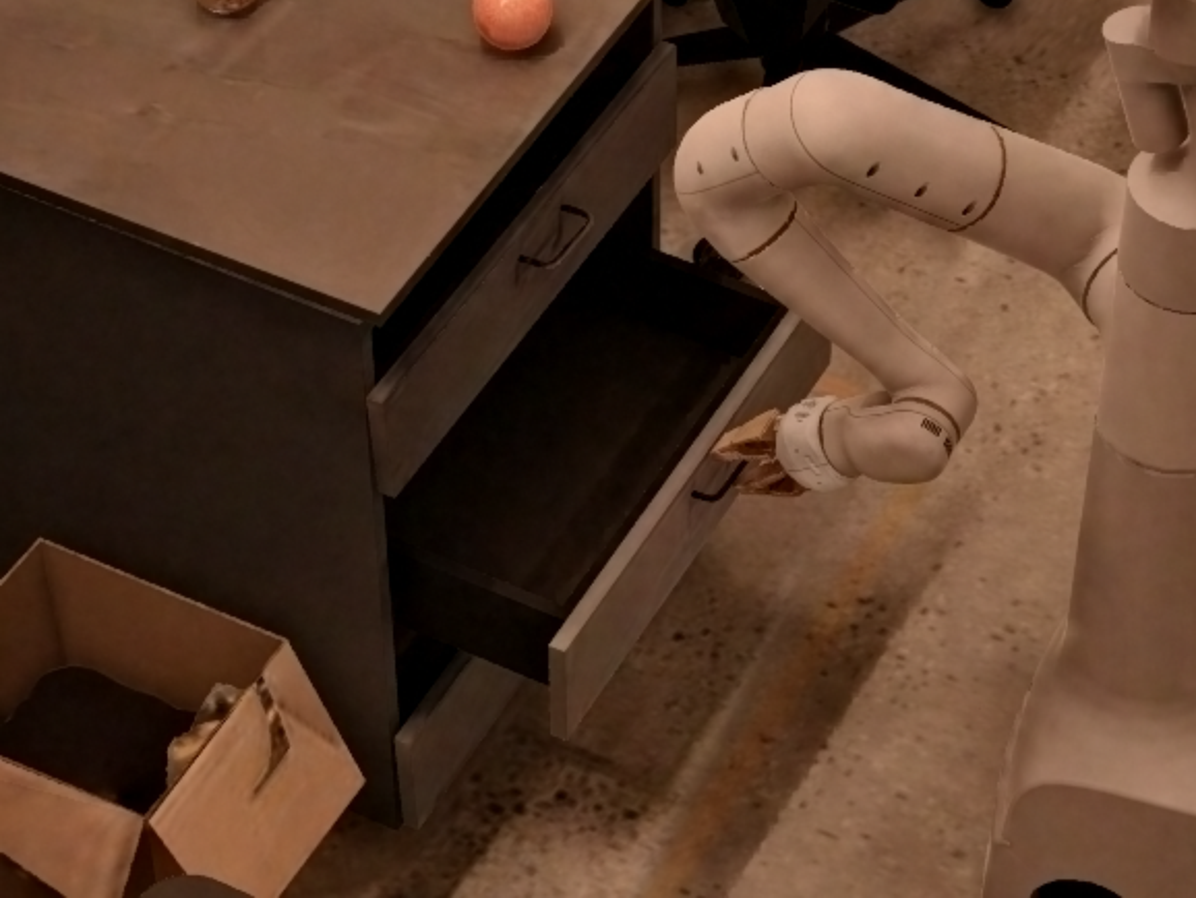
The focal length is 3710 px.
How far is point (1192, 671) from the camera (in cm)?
384.5
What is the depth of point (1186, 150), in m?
3.44
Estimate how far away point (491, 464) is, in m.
4.02
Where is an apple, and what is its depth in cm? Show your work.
Position in the image: (514, 11)
Endpoints: (474, 10), (552, 10)
Apparent span = 552 - 474 = 78 px
Actual span ≈ 7.8 cm
Distance = focal length × actual span / apparent span = 3710 × 7.8 / 78 = 371.0 cm
